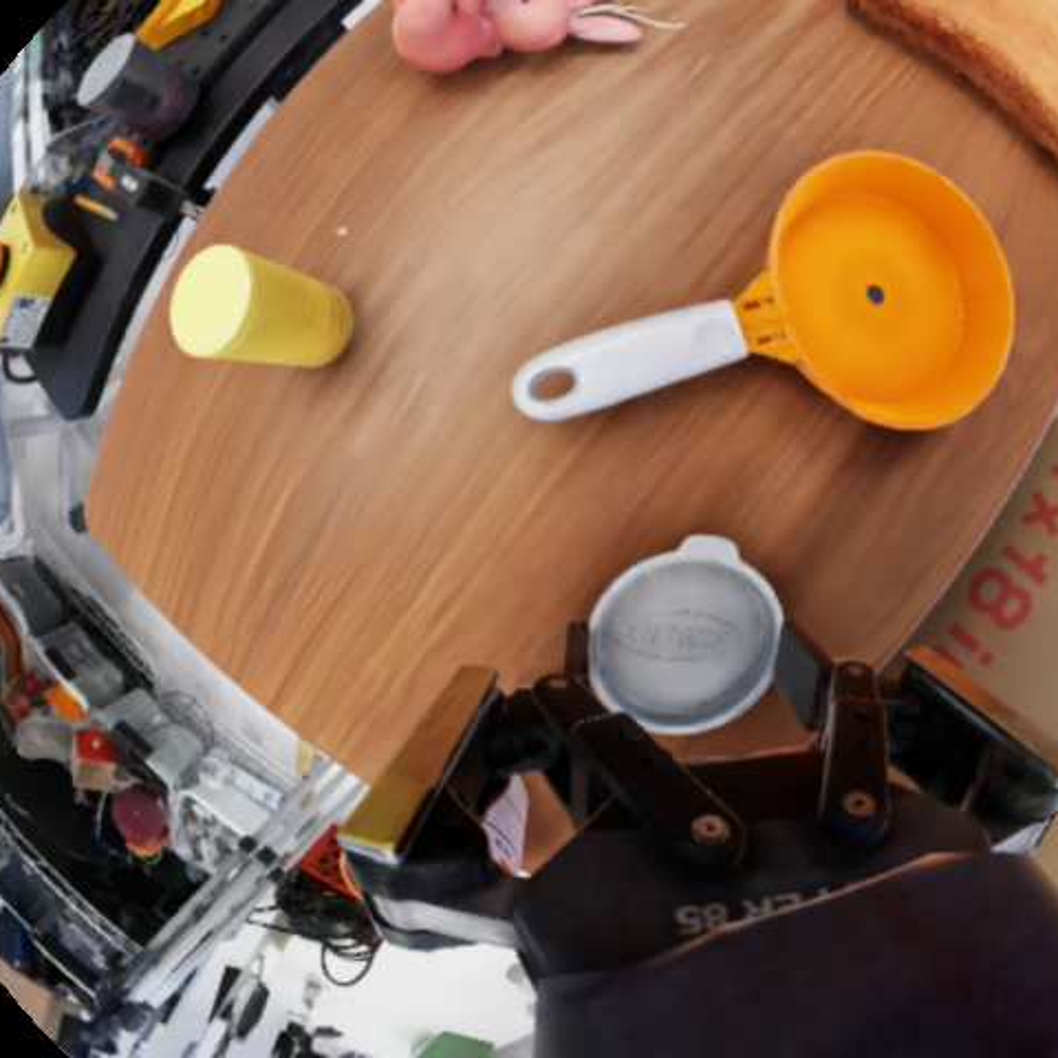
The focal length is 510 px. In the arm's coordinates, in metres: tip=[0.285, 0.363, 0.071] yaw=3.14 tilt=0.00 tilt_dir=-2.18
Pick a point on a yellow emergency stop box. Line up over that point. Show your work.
Yellow emergency stop box: at (47, 318)
Spot straight below the gripper: (676, 625)
Gap right in the picture: about -0.365 m
Gap up in the picture: about 0.162 m
Picture right, in the arm's axes = (cos(yaw), sin(yaw)) = (cos(3.14), sin(3.14)) = (-1.000, 0.002)
Picture up, in the arm's axes = (-sin(yaw), cos(yaw)) = (-0.002, -1.000)
Move = gap right * picture right + gap up * picture up = -0.365 * (-1.000, 0.002) + 0.162 * (-0.002, -1.000) = (0.365, -0.163) m
Target = tip + move = (0.285, 0.363) + (0.365, -0.163) = (0.650, 0.200) m
Length of the move = sqrt(0.365^2 + (-0.163)^2) = 0.400 m
Lined up to begin with (within 0.02 m)? 0.400 >= 0.02, so no
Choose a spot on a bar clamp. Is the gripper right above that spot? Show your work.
Bar clamp: at (148, 197)
Spot straight below the gripper: (676, 625)
Gap right in the picture: about -0.240 m
Gap up in the picture: about 0.197 m
Picture right, in the arm's axes = (cos(yaw), sin(yaw)) = (cos(3.14), sin(3.14)) = (-1.000, 0.002)
Picture up, in the arm's axes = (-sin(yaw), cos(yaw)) = (-0.002, -1.000)
Move = gap right * picture right + gap up * picture up = -0.240 * (-1.000, 0.002) + 0.197 * (-0.002, -1.000) = (0.240, -0.197) m
Target = tip + move = (0.285, 0.363) + (0.240, -0.197) = (0.525, 0.166) m
Length of the move = sqrt(0.240^2 + (-0.197)^2) = 0.310 m
Lined up (within 0.02 m)? 0.310 >= 0.02, so no
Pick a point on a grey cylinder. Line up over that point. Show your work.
Grey cylinder: at (170, 126)
Spot straight below the gripper: (676, 625)
Gap right in the picture: about -0.256 m
Gap up in the picture: about 0.254 m
Picture right, in the arm's axes = (cos(yaw), sin(yaw)) = (cos(3.14), sin(3.14)) = (-1.000, 0.002)
Picture up, in the arm's axes = (-sin(yaw), cos(yaw)) = (-0.002, -1.000)
Move = gap right * picture right + gap up * picture up = -0.256 * (-1.000, 0.002) + 0.254 * (-0.002, -1.000) = (0.255, -0.255) m
Target = tip + move = (0.285, 0.363) + (0.255, -0.255) = (0.540, 0.108) m
Length of the move = sqrt(0.255^2 + (-0.255)^2) = 0.361 m
Lined up to begin with (within 0.02 m)? 0.361 >= 0.02, so no
